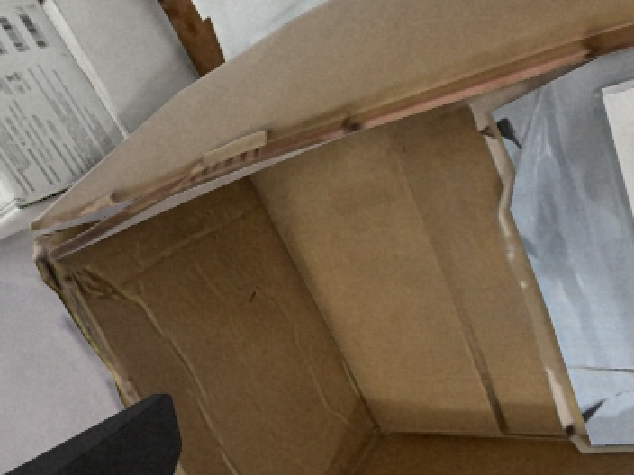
[request] Give me the range from the camera to the white product box at (33, 119).
[reply] approx. 40.7 cm
[request] camera to pixel (195, 371) distance pls
[reply] approx. 43.9 cm
[request] What distance is pixel (135, 110) from the camera at?
[reply] approx. 44.9 cm
[request] Farther one, pixel (593, 108) or pixel (190, 236)?
[reply] pixel (190, 236)
[request] Would you say pixel (258, 267) or pixel (395, 99) is farther from the camera?
[reply] pixel (258, 267)
